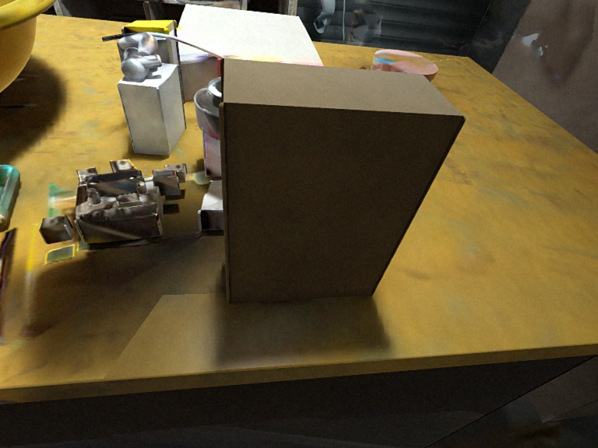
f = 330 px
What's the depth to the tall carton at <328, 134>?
0.146 m
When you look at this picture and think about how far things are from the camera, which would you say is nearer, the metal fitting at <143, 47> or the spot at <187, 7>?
The metal fitting at <143, 47>
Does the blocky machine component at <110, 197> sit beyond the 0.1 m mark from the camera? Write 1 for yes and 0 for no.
1
